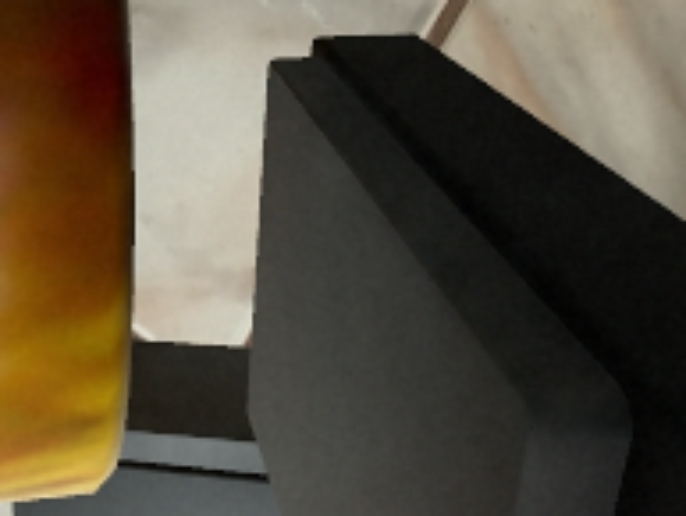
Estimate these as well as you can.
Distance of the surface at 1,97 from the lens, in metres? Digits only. 0.051
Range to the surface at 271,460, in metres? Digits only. 0.069
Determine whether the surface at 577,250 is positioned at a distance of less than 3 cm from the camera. Nope.
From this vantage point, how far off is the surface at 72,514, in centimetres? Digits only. 9.8
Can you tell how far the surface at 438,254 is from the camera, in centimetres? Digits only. 4.2
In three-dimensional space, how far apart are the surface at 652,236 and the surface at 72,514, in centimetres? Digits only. 7.0
